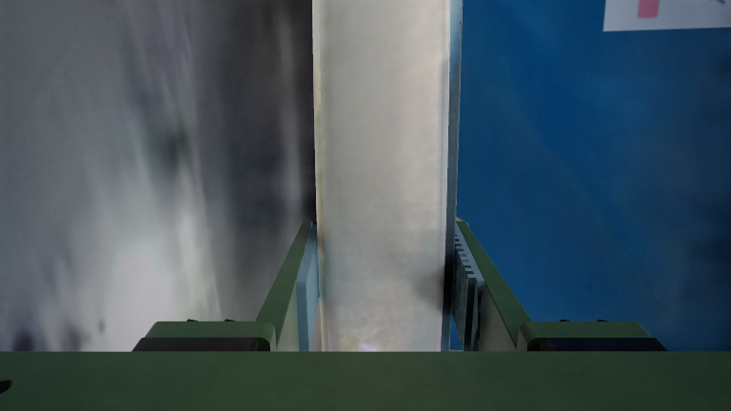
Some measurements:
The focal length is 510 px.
Is the surface at 727,36 still farther away than 0.056 meters along the line the tool tip is pointing?
Yes

wrist cam: the surface at 551,275 above or below the jaws' center line, how far
Down: 0.075 meters

Tool tip moves 0.3 meters along its heading. Still short of the surface at 551,275 afterwards?
No

Please state the horizontal and vertical adjustment that aligns the gripper's axis with the surface at 727,36.
Right: 0.197 meters, then up: 0.074 meters

